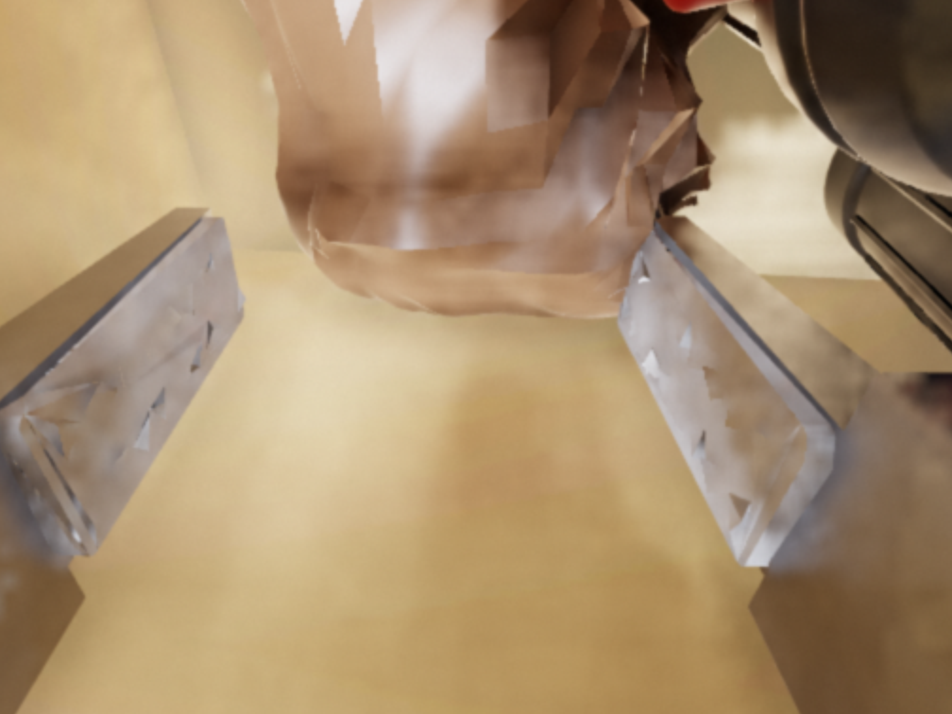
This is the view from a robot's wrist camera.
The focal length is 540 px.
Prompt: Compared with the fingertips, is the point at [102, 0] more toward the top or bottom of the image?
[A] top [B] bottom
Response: [A] top

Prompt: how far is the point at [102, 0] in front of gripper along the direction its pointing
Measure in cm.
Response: 1.5 cm

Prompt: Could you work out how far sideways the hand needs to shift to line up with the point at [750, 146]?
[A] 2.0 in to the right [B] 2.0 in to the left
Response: [A] 2.0 in to the right

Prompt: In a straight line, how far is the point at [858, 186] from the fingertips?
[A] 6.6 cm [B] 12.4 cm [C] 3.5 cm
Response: [A] 6.6 cm

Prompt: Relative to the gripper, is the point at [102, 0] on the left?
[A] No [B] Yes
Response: [B] Yes

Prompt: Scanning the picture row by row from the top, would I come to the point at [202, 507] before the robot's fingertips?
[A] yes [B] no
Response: [B] no

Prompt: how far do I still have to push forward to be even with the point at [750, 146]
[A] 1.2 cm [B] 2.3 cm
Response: [B] 2.3 cm

